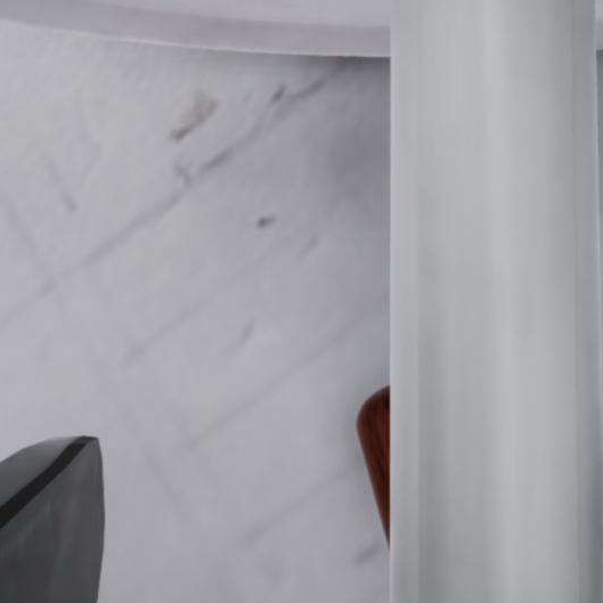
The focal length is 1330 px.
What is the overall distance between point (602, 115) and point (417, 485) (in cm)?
12.2

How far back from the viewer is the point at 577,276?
0.112 m

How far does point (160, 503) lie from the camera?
0.234 metres

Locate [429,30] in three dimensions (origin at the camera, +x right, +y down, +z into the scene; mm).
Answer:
(11, -23, 113)

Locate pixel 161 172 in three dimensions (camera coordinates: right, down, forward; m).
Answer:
(-0.026, -0.024, 0.244)

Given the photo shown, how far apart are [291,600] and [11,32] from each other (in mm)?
121

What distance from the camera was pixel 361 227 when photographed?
229 mm

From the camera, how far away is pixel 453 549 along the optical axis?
0.360 feet

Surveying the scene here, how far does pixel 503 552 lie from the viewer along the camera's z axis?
0.356 feet

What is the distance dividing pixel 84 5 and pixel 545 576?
125 millimetres

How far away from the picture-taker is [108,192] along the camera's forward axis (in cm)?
24.7

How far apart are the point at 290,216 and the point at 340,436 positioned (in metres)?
0.040

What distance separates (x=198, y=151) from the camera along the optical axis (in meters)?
0.242

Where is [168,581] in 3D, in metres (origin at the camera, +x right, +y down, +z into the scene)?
(-0.022, 0.047, 0.231)

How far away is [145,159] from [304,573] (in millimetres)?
80

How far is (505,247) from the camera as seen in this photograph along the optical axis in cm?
11.0

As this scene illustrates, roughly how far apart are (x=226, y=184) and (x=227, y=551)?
2.51 inches

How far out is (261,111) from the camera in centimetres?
23.9
